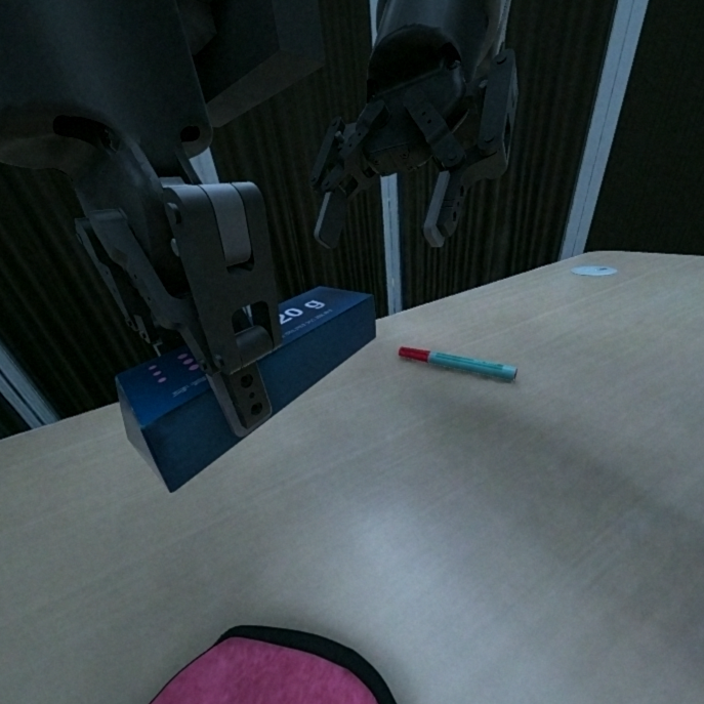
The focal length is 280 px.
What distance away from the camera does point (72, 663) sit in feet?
0.488

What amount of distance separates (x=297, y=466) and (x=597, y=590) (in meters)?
0.210

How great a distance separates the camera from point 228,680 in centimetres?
12.4

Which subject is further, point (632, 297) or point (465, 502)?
point (632, 297)

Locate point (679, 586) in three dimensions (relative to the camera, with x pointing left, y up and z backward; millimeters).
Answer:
(-175, -127, -157)

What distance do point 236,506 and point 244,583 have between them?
0.194ft

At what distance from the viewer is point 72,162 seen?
0.097m

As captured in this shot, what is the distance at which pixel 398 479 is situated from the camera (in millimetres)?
231

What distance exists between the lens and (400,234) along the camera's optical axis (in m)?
0.916

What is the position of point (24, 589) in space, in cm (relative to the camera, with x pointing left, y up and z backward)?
(23.1, -16.7, -18.4)

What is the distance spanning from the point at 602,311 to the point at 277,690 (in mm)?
583

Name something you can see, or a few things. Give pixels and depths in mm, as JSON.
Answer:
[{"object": "dark blue box", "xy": [175, 444], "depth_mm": 113}]

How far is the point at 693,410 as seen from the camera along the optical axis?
26.2cm

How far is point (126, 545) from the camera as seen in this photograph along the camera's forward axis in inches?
8.04

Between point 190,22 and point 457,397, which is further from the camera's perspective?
point 457,397

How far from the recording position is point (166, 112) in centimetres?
8.5

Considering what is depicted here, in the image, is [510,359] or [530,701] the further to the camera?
[510,359]

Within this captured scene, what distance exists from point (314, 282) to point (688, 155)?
0.991 metres
